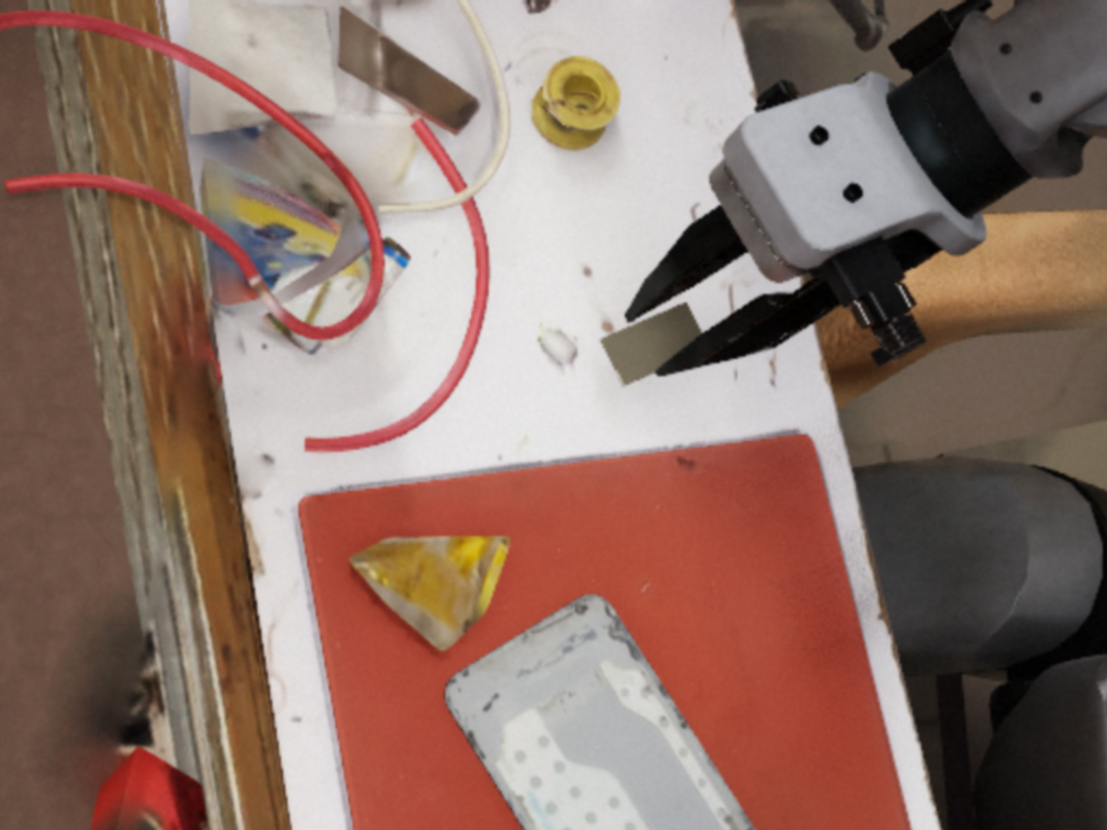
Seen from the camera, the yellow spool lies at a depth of 62.3 centimetres.
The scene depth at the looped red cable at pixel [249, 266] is 57.9 centimetres.
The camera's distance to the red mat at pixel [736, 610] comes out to 60.0 centimetres.
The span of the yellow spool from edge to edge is 3.0 centimetres.
